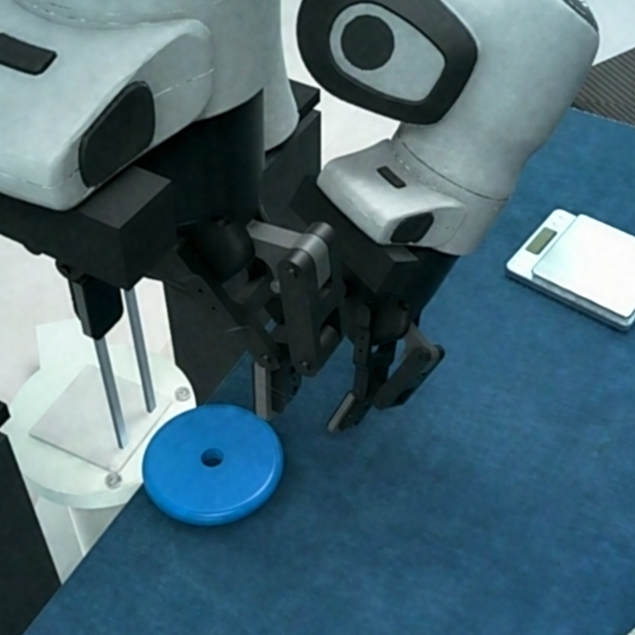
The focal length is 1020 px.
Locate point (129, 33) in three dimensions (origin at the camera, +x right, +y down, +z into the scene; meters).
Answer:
(-0.053, -0.081, 0.289)

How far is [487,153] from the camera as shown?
62.4cm

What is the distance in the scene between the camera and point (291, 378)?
426mm

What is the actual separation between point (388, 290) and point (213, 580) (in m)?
0.249

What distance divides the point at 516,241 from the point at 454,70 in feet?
1.287

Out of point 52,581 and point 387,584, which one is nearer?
point 387,584

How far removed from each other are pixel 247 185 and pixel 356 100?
273 millimetres

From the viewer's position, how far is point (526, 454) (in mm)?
793

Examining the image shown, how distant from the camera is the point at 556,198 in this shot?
3.294ft

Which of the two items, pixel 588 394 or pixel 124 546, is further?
pixel 588 394

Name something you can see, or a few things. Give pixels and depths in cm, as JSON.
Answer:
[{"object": "blue disc", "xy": [182, 461], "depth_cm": 77.4}, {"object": "kitchen scale", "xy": [573, 265], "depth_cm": 91.3}]

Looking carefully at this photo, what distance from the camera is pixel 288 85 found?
3.438ft

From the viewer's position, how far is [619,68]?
63.95 inches

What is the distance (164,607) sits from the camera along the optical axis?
708mm

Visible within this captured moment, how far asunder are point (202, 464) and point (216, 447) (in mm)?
18

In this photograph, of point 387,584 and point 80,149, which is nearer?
point 80,149

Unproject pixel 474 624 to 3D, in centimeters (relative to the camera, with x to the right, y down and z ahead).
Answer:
(10.7, 20.9, 69.8)

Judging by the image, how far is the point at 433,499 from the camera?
76.6 cm
